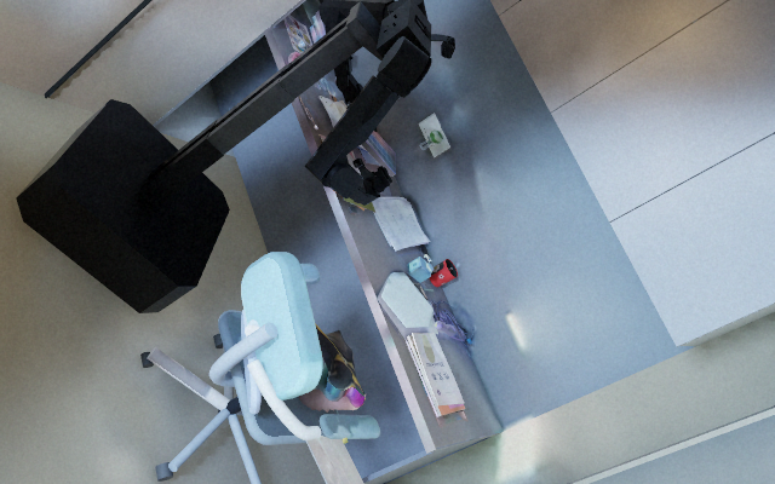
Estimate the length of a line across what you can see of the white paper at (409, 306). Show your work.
Actual size ~ 21.8 cm
Endpoints: (388, 279), (426, 326)
Apparent size = sqrt((426 - 388)**2 + (326 - 279)**2) = 60 px
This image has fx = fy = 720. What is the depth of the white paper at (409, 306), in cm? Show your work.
Depth = focal length * actual size / apparent size = 720 * 21.8 / 60 = 261.6 cm
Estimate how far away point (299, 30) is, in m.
3.058
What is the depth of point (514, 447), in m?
2.682
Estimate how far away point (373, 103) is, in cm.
201.5
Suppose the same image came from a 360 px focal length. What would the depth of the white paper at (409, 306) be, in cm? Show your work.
Depth = focal length * actual size / apparent size = 360 * 21.8 / 60 = 130.8 cm
